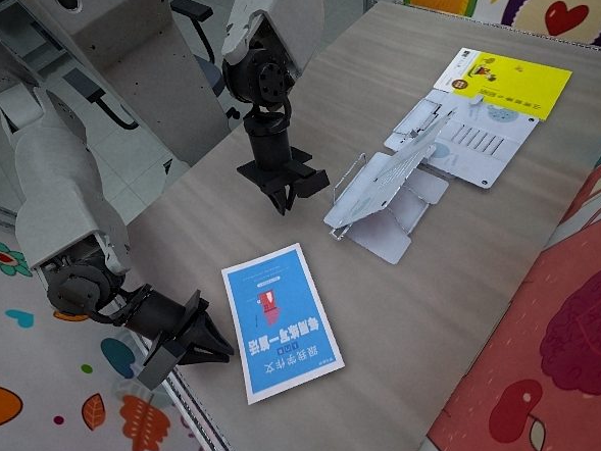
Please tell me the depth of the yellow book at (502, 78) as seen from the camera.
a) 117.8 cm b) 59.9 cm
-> b) 59.9 cm
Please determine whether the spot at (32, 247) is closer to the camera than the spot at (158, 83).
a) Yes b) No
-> a) Yes
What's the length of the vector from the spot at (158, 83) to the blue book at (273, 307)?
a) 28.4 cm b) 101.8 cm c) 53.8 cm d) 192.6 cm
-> c) 53.8 cm
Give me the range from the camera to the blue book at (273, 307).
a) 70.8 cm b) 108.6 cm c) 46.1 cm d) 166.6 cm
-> c) 46.1 cm
